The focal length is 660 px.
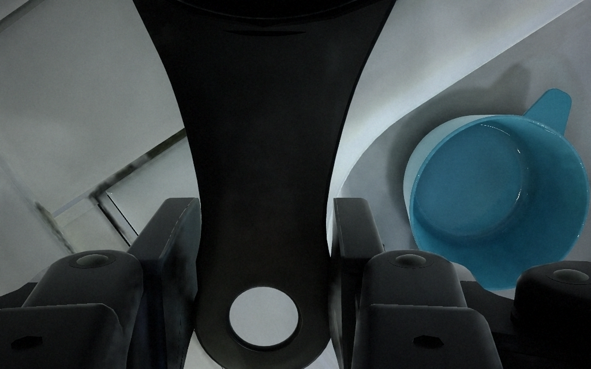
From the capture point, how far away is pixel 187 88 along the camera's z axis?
0.349 ft

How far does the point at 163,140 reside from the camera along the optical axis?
0.211 metres

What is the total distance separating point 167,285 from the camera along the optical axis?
0.094 metres

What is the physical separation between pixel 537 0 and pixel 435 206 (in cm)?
22.0

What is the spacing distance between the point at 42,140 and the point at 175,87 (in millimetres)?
121

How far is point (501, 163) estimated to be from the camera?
406mm

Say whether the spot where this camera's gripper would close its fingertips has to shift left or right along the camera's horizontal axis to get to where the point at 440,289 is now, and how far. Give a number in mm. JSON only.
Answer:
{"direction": "right", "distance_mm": 22}

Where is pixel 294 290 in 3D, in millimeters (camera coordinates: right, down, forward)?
(0, 19, 118)

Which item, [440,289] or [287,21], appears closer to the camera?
[440,289]

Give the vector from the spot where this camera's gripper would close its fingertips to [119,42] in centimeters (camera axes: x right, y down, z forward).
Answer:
(-4.9, -5.7, 7.4)

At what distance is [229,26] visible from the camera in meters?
0.103

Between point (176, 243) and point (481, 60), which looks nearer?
point (176, 243)

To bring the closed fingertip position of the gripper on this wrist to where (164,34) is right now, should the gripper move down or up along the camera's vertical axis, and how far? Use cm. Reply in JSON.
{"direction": "up", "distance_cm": 3.7}

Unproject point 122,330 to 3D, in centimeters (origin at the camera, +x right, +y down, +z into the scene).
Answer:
(-1.7, 1.5, 6.6)

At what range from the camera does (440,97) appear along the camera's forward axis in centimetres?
39.3

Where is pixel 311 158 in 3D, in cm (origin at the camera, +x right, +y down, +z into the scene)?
(0.3, -0.4, 11.0)

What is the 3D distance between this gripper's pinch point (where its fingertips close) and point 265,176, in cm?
2.4

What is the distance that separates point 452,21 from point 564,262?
0.135 meters

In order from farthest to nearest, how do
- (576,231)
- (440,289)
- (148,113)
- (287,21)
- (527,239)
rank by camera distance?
(527,239) → (576,231) → (148,113) → (287,21) → (440,289)

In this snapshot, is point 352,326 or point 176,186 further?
point 176,186

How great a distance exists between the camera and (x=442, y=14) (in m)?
0.202

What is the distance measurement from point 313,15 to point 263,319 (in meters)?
0.142

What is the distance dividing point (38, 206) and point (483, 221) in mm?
284

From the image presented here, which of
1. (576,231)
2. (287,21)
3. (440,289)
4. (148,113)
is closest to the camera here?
(440,289)

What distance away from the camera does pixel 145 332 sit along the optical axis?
0.089 m

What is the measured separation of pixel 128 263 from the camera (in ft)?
0.272
